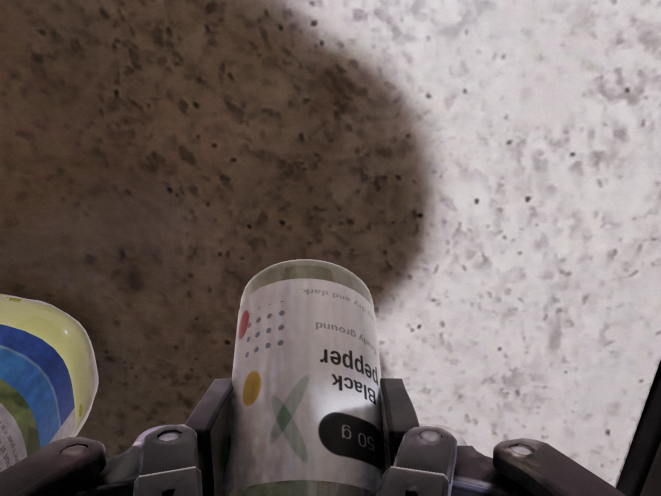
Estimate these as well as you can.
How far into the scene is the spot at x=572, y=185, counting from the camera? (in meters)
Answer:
0.240 m or so.
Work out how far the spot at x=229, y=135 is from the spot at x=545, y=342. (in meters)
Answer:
Around 0.180 m.
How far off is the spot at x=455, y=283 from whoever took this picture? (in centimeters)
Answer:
I'd estimate 25.7 cm.
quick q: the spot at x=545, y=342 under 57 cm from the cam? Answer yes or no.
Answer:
Yes
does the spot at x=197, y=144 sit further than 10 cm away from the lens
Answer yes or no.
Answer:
Yes
